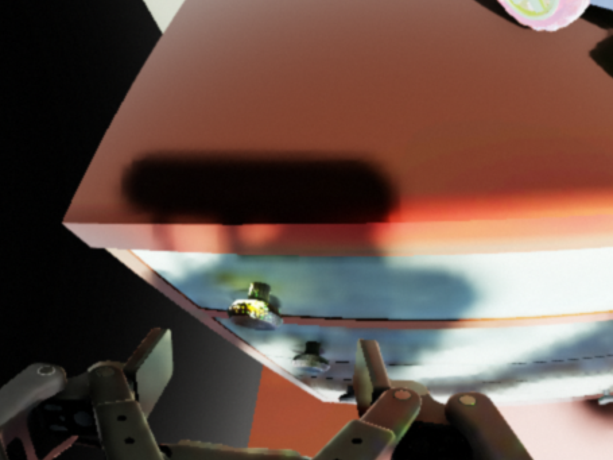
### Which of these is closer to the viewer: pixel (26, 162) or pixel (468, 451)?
pixel (468, 451)

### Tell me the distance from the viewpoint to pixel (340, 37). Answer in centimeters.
around 24.6 centimeters

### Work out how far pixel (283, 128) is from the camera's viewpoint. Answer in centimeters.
around 21.5 centimeters

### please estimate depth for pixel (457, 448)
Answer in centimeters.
around 10.2 centimeters

